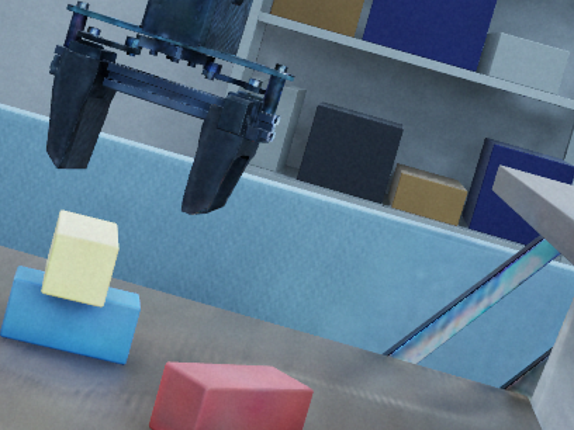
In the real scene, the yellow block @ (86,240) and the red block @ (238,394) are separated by 11.2 centimetres, point to point.
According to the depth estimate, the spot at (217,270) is 101.9 centimetres from the camera.
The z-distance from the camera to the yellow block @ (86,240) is 60.3 centimetres.
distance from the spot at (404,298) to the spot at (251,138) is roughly 50.9 centimetres
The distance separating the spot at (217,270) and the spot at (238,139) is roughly 50.3 centimetres.
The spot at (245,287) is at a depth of 101.9 centimetres.
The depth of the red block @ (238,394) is 54.2 centimetres.
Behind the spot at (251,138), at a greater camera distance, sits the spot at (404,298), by 49.0 centimetres.
